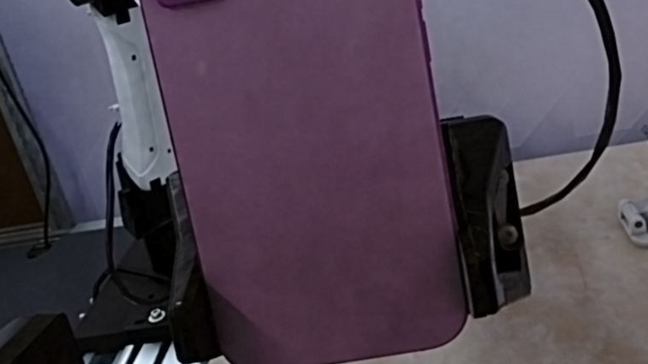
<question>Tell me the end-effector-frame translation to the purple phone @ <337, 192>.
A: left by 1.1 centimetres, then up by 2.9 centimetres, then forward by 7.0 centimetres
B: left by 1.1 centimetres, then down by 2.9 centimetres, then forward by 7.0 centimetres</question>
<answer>B</answer>
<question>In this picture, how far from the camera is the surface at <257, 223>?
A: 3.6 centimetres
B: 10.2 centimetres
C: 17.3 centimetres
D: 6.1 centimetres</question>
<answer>C</answer>
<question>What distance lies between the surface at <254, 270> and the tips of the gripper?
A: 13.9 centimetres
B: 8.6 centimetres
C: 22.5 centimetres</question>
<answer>B</answer>
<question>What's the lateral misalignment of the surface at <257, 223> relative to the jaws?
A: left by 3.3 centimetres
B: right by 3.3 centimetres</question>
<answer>A</answer>
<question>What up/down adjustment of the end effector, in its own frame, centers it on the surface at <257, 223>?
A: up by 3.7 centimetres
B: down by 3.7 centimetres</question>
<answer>B</answer>
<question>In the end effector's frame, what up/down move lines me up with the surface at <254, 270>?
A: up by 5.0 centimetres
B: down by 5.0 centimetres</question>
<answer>B</answer>
